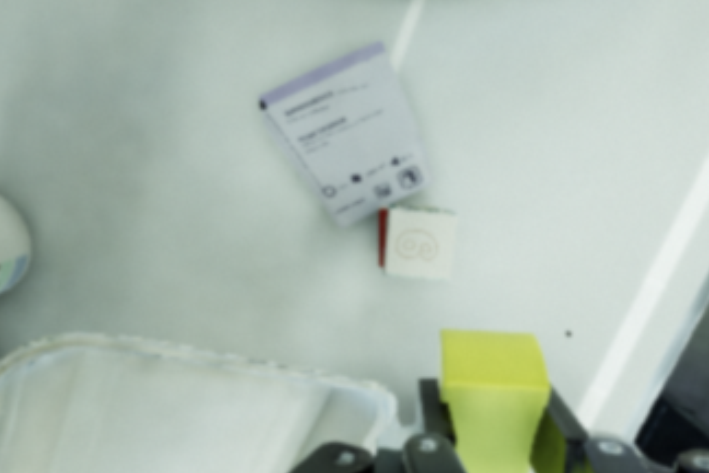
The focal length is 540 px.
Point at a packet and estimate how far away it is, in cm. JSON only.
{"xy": [340, 136], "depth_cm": 28.2}
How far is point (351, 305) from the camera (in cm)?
30.6
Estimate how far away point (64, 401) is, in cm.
22.1
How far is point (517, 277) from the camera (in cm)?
30.2
